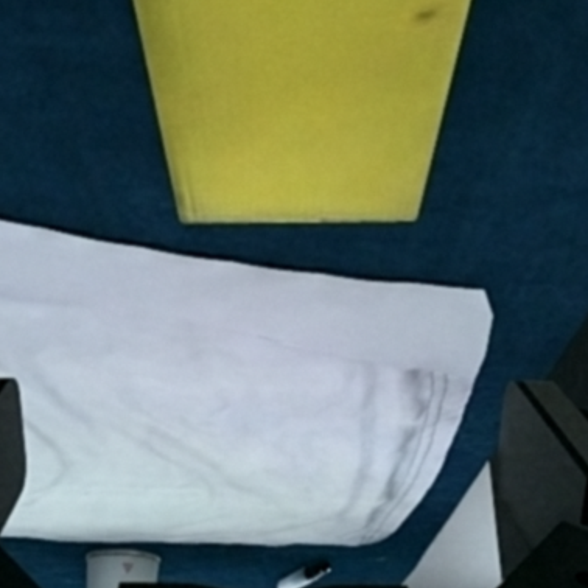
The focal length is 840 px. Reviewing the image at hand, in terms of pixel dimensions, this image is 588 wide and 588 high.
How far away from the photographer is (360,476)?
0.56 meters

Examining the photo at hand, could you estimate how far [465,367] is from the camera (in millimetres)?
404

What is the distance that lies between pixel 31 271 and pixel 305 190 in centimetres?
13.1

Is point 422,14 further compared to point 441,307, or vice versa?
point 441,307

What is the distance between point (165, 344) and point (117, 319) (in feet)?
0.10

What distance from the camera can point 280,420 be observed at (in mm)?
462

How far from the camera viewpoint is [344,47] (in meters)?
0.19

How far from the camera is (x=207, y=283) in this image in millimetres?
325

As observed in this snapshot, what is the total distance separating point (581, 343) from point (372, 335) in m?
0.64

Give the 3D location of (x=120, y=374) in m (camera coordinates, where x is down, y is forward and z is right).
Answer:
(0.039, 0.403, -0.084)

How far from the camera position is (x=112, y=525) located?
2.272 feet

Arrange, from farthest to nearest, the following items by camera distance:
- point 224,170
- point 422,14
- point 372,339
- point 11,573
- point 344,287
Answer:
point 372,339, point 344,287, point 224,170, point 422,14, point 11,573

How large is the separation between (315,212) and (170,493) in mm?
403

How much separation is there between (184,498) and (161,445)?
12.4 cm

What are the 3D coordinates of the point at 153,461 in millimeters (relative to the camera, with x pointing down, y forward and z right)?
(107, 529, -90)

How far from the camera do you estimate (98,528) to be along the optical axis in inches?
27.66

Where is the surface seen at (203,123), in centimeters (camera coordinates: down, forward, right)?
(-4.2, 21.1, -2.3)

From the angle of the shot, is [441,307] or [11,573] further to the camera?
[441,307]

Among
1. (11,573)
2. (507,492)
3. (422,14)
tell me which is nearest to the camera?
(11,573)

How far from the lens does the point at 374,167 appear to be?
228 mm

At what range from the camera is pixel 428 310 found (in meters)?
0.35

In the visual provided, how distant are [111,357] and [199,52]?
0.721 feet
